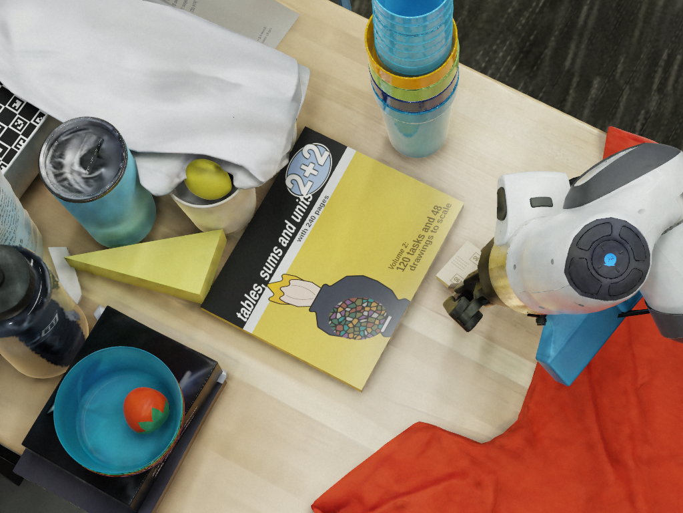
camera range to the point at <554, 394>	1.6 meters
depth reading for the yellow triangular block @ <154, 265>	1.7 meters
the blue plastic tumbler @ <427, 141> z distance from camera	1.7 meters
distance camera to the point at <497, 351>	1.7 meters
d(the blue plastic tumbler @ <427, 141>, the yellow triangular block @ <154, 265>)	0.3 meters
